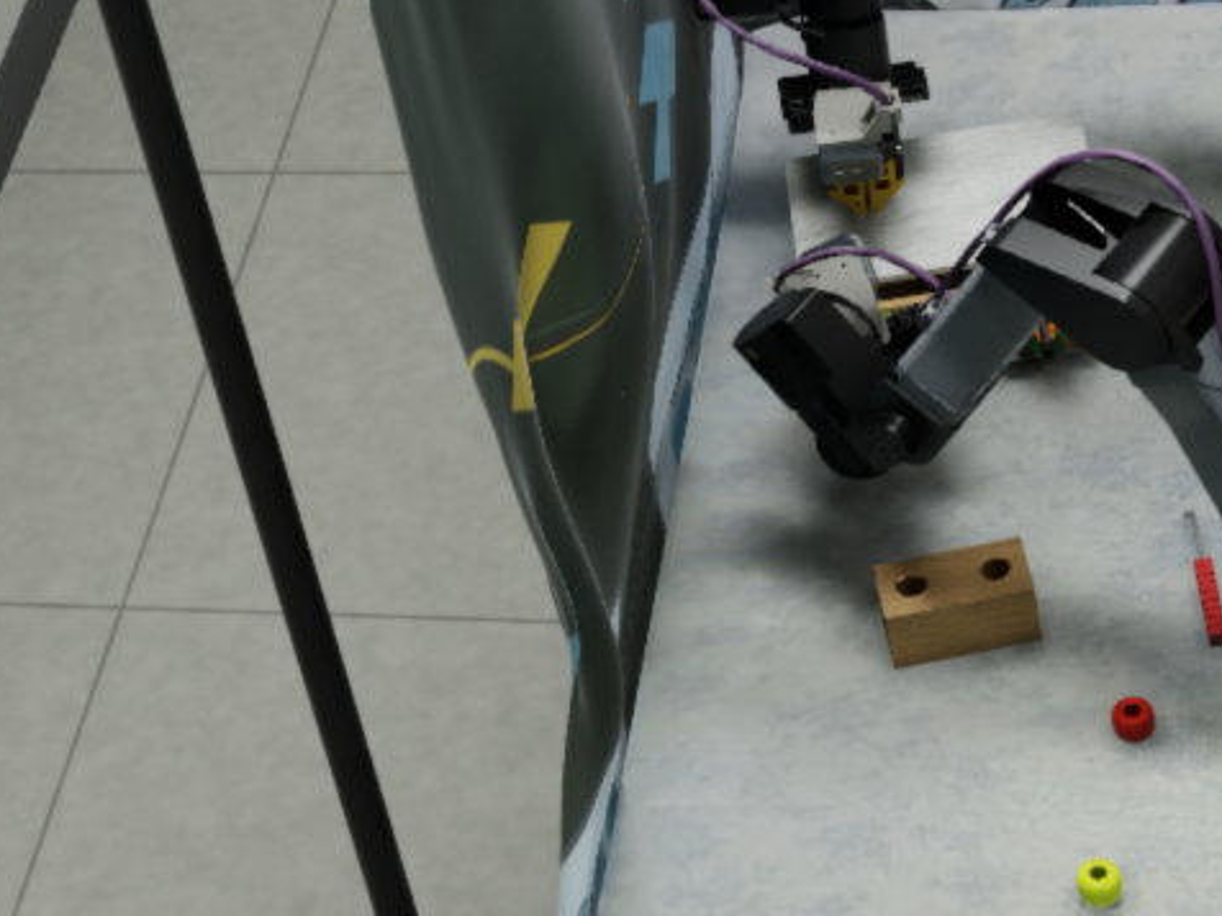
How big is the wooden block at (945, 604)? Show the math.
Real size: about 10.1 cm
Edge pixels: (883, 617), (1034, 587)
Size in the image = sqrt((1034 - 883)^2 + (617 - 587)^2) = 154 px
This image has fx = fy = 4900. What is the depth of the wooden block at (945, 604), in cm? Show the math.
Distance from the camera = focal length * real size / size in the image = 4900 * 10.1 / 154 = 321.4 cm
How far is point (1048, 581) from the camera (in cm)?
329.3
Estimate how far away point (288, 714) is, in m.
4.379
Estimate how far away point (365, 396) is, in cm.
466.4
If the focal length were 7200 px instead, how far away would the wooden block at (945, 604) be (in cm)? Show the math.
Distance from the camera = focal length * real size / size in the image = 7200 * 10.1 / 154 = 472.2 cm
